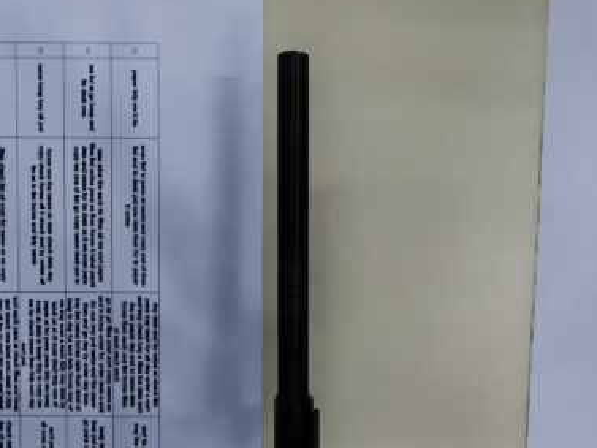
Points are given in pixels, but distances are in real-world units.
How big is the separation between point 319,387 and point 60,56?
144mm

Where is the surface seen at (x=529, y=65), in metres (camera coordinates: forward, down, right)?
(0.180, -0.054, 0.079)

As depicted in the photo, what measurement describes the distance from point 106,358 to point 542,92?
0.175 metres

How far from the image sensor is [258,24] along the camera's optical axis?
178 millimetres

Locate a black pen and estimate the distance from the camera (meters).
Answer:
(296,423), 0.153 meters

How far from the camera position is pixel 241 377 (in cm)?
20.2

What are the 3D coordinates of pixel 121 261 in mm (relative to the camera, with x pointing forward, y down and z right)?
(195, 12, -60)

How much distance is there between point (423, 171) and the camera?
0.618 ft

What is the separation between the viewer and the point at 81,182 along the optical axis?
0.624ft

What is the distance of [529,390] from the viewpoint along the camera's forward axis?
202 mm

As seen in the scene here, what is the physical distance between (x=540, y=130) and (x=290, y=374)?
0.115 metres

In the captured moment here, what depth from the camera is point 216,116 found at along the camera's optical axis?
18.5 cm

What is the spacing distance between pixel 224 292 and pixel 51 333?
0.061 meters

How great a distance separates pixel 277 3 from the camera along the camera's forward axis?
0.584ft

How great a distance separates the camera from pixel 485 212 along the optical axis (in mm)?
191
